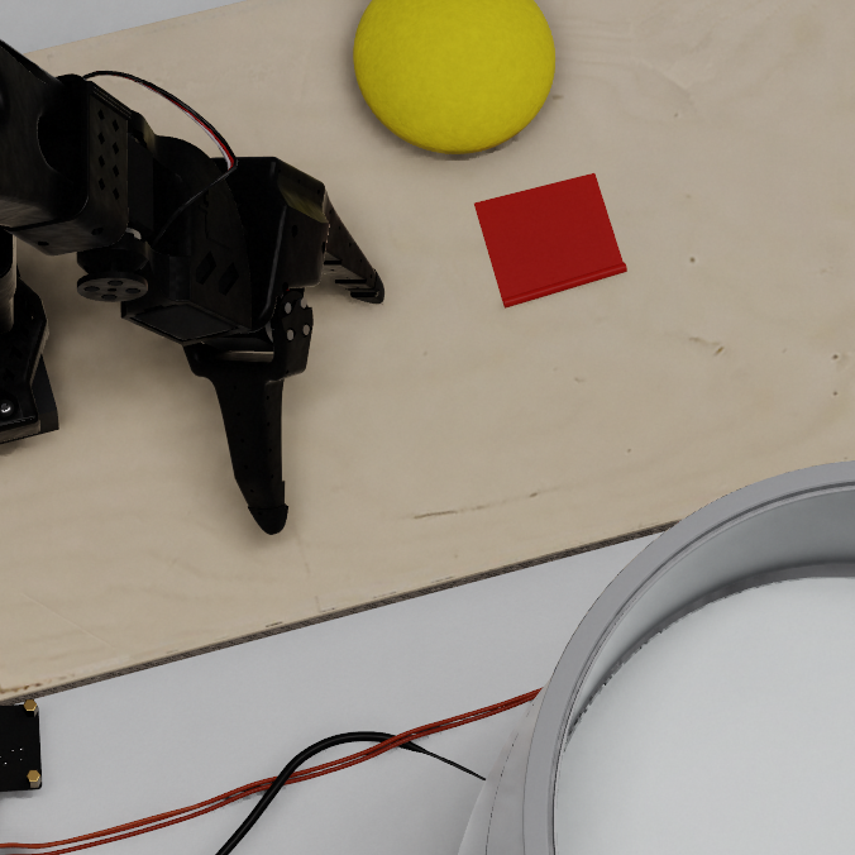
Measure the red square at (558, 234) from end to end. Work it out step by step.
Physical size ≈ 4.9 cm
Edges: (489, 255), (609, 219)
Size in the image = √((609 - 489)² + (255 - 219)²) = 125 px
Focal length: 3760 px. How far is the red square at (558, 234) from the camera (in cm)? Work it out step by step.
Depth = focal length × physical size / size in the image = 3760 × 4.9 / 125 = 147.4 cm
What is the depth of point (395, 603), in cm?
140.4
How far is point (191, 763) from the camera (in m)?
1.380
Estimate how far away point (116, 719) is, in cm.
138.3
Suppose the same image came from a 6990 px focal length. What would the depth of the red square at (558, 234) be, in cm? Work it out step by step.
Depth = focal length × physical size / size in the image = 6990 × 4.9 / 125 = 274.0 cm
